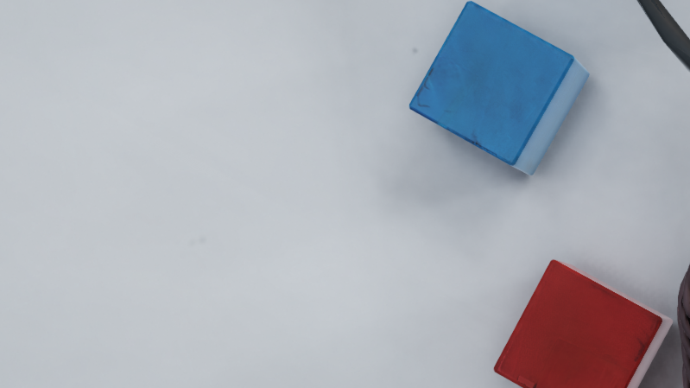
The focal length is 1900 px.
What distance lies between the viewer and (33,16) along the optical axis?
0.85 meters

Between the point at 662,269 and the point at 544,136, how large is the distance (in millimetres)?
73

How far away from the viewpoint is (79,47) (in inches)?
33.39

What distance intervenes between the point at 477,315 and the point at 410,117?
89mm

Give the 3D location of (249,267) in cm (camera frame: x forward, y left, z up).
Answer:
(82.1, 4.1, -3.2)

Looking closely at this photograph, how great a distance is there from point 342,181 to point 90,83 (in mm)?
125

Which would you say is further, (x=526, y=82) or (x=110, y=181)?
(x=110, y=181)

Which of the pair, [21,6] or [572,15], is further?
[21,6]

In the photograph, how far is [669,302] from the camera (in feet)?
2.54

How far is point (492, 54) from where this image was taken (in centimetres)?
75.0

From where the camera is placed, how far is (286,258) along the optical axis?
0.82 m

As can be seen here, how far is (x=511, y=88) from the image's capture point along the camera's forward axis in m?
0.75

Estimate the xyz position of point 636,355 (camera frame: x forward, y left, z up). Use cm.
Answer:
(72.8, -11.2, -6.2)

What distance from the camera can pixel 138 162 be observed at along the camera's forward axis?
0.84 meters

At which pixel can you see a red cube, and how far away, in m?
(569, 336), 0.735 m

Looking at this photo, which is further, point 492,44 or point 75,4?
point 75,4

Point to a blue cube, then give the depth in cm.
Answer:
(500, 111), 74.7 cm

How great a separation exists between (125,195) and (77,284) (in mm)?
45

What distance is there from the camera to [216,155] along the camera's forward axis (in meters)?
0.83
